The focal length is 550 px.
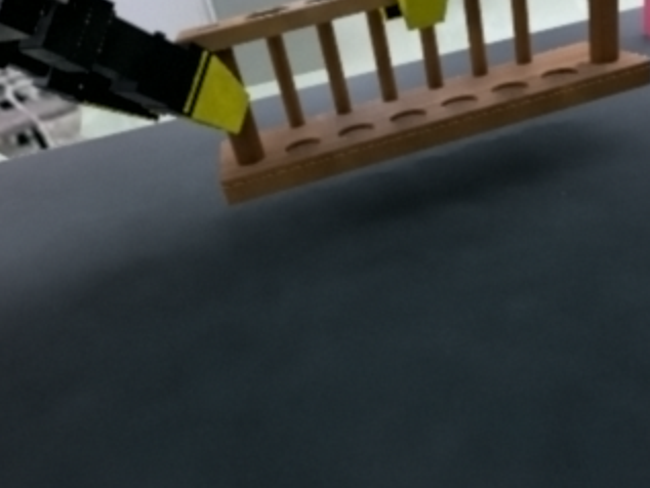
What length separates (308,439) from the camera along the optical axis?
0.189 m

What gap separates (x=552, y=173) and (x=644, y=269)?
3.77 inches

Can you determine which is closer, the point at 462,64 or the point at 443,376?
the point at 443,376

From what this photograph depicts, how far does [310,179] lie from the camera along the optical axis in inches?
11.15

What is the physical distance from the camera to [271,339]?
0.777ft

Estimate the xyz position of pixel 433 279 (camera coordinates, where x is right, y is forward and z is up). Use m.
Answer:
(0.049, 0.243, -0.015)

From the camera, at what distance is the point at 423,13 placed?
0.245m

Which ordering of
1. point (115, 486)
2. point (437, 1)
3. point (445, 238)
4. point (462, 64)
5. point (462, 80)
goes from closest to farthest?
point (115, 486), point (437, 1), point (445, 238), point (462, 80), point (462, 64)

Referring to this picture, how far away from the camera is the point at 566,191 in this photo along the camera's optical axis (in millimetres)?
277

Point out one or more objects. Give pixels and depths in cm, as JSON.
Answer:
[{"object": "wooden test tube rack", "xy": [415, 117], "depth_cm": 30.0}]

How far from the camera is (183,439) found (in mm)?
203

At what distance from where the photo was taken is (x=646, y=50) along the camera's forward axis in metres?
0.433

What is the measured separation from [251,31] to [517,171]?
0.549ft

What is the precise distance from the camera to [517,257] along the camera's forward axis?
242 millimetres

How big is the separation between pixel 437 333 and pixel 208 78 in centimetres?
13.1

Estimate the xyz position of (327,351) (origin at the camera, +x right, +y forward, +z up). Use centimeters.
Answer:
(0.2, 22.2, -4.1)

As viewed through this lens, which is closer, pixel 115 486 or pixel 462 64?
pixel 115 486

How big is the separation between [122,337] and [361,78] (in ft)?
1.279
